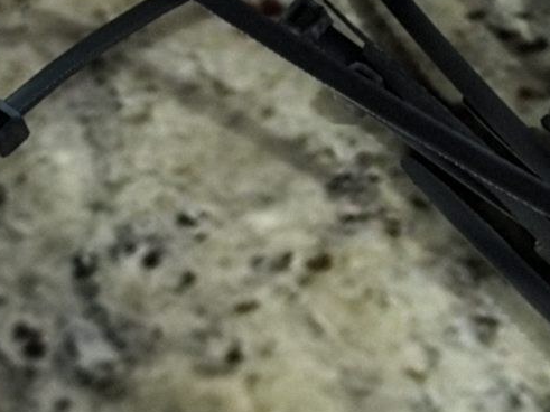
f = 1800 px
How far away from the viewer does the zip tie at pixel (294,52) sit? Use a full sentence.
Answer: Looking through the camera, the zip tie at pixel (294,52) is about 0.297 m away.
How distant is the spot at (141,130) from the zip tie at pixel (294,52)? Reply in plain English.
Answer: Straight-line distance, the zip tie at pixel (294,52) to the spot at (141,130): 0.037 m.
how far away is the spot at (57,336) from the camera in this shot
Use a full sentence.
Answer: The spot at (57,336) appears at a camera distance of 0.300 m.
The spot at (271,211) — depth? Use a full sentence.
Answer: Looking through the camera, the spot at (271,211) is about 0.310 m away.
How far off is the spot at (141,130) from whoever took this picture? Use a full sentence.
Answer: The spot at (141,130) has a depth from the camera of 0.319 m.
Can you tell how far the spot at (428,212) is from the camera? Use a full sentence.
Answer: The distance from the camera to the spot at (428,212) is 0.309 m.
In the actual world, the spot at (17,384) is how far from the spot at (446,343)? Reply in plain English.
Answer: Straight-line distance, the spot at (17,384) to the spot at (446,343): 0.071 m.
